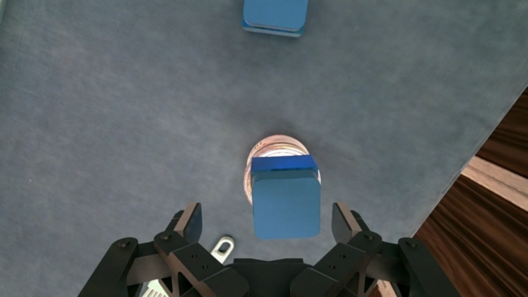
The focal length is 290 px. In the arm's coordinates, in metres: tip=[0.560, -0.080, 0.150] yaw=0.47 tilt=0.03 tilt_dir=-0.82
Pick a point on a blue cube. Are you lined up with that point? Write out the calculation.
Blue cube: at (283, 199)
Where the gripper would land: (265, 180)
Gap right in the image: about 0.016 m
Gap up in the image: about -0.018 m
Image right, in the arm's axes = (cos(yaw), sin(yaw)) = (cos(0.47), sin(0.47)) = (0.892, 0.453)
Image up, in the arm's axes = (-sin(yaw), cos(yaw)) = (-0.453, 0.892)
Move = gap right * image right + gap up * image up = 0.016 * (0.892, 0.453) + (-0.018) * (-0.453, 0.892) = (0.022, -0.009) m
Target = tip + move = (0.560, -0.080) + (0.022, -0.009) = (0.582, -0.089) m
Length of the move = sqrt(0.022^2 + (-0.009)^2) = 0.024 m
Lined up (within 0.02 m)? 0.024 >= 0.02, so no
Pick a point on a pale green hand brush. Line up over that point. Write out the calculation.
Pale green hand brush: at (220, 257)
Where the gripper would land: (265, 180)
Gap right in the image: about -0.061 m
Gap up in the image: about -0.163 m
Image right, in the arm's axes = (cos(yaw), sin(yaw)) = (cos(0.47), sin(0.47)) = (0.892, 0.453)
Image up, in the arm's axes = (-sin(yaw), cos(yaw)) = (-0.453, 0.892)
Move = gap right * image right + gap up * image up = -0.061 * (0.892, 0.453) + (-0.163) * (-0.453, 0.892) = (0.019, -0.173) m
Target = tip + move = (0.560, -0.080) + (0.019, -0.173) = (0.579, -0.253) m
Length of the move = sqrt(0.019^2 + (-0.173)^2) = 0.174 m
Lined up before moving (within 0.02 m)? 0.174 >= 0.02, so no
